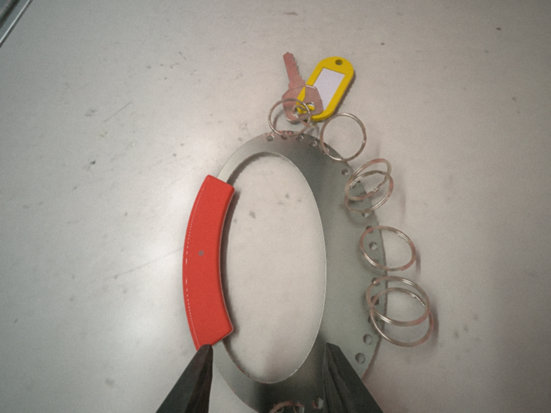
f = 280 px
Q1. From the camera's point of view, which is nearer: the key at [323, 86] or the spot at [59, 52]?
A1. The key at [323, 86]

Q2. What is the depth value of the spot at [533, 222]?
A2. 5.0 in

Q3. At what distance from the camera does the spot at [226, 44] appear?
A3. 7.3 in

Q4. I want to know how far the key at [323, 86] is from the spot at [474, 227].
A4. 4.3 in

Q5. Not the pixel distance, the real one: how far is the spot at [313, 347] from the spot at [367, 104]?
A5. 5.2 in

